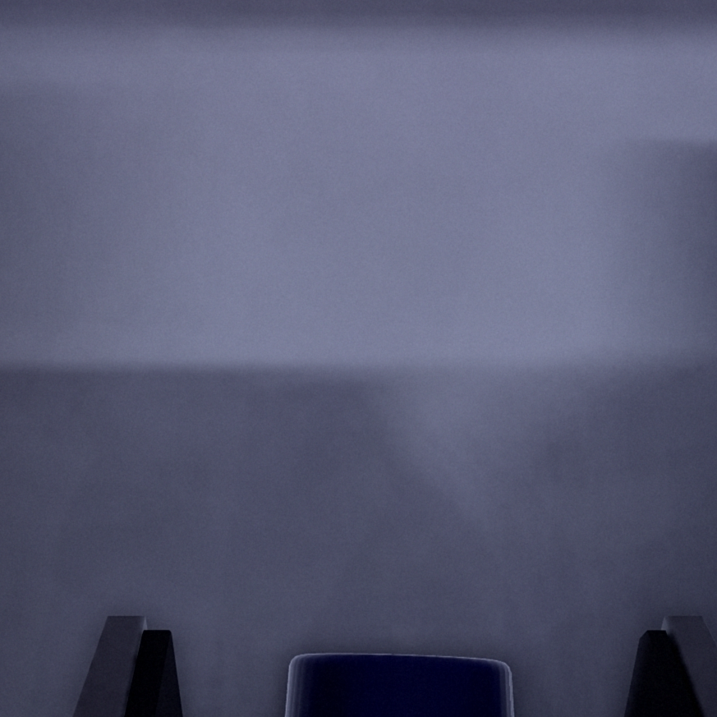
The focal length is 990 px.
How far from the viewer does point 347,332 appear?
16.1 centimetres

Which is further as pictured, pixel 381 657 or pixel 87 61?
pixel 87 61

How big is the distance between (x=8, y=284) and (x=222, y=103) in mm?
48

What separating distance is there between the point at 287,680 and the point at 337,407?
4.2 cm

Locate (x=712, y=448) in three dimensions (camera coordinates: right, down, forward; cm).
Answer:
(5.5, 1.4, 15.6)

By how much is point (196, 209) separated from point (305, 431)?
43 millimetres

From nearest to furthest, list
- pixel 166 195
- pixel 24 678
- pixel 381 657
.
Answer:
pixel 381 657 → pixel 24 678 → pixel 166 195

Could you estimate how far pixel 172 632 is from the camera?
14.5 cm

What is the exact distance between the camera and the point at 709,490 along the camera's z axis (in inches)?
6.04

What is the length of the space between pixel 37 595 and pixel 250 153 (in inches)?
3.16

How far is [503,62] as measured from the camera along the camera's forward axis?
0.178 metres

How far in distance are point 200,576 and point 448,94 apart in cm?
9.3

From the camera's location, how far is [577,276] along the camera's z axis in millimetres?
165

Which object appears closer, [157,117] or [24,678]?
[24,678]

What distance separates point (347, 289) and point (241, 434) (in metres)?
0.030

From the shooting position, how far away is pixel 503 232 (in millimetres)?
167

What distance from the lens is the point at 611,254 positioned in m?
0.166

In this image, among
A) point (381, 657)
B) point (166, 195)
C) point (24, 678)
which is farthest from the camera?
point (166, 195)

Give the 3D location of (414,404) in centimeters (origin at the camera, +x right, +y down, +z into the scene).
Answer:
(0.9, 0.7, 15.7)

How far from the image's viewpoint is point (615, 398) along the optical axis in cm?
15.8

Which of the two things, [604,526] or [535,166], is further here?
[535,166]

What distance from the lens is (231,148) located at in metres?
0.172

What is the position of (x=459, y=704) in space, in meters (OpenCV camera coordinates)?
(0.011, 0.038, 0.109)
